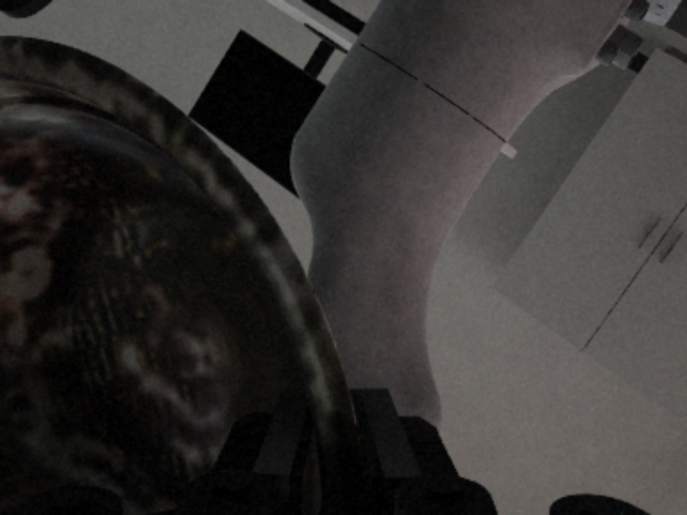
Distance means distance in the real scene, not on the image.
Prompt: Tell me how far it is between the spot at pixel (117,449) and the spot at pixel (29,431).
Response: about 0.8 in

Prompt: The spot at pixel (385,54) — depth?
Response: about 20.0 in

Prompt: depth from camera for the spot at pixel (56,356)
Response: about 8.4 in

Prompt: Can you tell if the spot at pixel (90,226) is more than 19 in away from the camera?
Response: no

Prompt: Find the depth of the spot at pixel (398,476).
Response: about 4.7 in

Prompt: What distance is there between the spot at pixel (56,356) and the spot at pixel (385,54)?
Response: about 13.2 in

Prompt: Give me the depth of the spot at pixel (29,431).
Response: about 8.4 in

